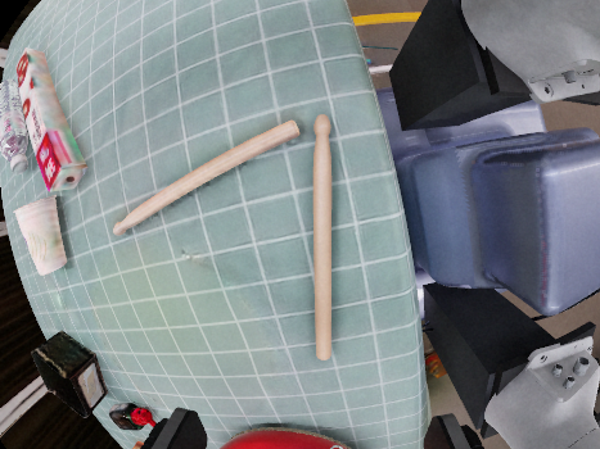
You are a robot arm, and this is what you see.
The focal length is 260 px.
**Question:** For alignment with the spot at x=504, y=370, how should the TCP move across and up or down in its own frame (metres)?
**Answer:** 0.236 metres right / 0.138 metres down.

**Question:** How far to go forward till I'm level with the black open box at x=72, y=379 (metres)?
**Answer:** 0.112 metres.

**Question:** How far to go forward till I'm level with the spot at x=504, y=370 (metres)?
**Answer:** 0.157 metres.

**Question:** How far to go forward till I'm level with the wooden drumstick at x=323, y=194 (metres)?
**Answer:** 0.154 metres.

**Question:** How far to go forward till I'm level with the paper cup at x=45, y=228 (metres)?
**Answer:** 0.136 metres.

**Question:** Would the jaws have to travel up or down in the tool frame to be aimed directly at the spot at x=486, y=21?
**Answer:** Up.

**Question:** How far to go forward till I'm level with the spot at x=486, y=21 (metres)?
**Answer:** 0.132 metres.

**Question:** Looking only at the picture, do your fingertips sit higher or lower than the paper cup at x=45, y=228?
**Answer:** Lower.

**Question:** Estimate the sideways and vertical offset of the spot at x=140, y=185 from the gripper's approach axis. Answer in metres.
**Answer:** 0.196 metres left / 0.093 metres up.

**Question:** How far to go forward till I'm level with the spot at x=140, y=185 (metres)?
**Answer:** 0.173 metres.

